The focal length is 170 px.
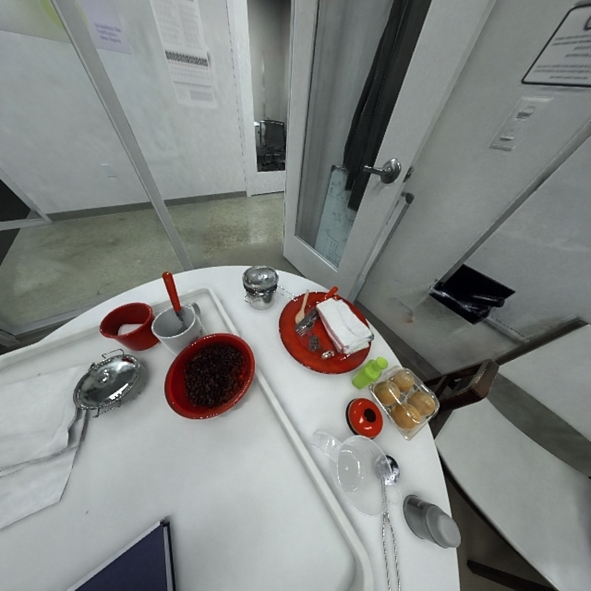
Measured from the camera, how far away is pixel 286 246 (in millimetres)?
1807

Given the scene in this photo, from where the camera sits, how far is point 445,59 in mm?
551

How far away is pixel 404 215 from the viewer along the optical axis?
36.73 inches

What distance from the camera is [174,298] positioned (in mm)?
368

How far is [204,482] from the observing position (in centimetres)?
28.2

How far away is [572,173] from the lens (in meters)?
0.516

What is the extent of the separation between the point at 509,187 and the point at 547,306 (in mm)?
461

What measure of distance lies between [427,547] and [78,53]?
65.03 inches

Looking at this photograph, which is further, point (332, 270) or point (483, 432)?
point (332, 270)

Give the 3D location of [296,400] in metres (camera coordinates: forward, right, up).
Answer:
(0.376, 0.003, -0.228)

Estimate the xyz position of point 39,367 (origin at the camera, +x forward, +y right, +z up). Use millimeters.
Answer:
(366, -541, -153)

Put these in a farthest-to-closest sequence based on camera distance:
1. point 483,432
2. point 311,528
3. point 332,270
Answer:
point 332,270 → point 483,432 → point 311,528

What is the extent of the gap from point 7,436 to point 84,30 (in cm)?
124.7

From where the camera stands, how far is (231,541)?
247 mm

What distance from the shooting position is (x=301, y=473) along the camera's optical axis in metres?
0.299

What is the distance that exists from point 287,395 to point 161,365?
0.294 metres
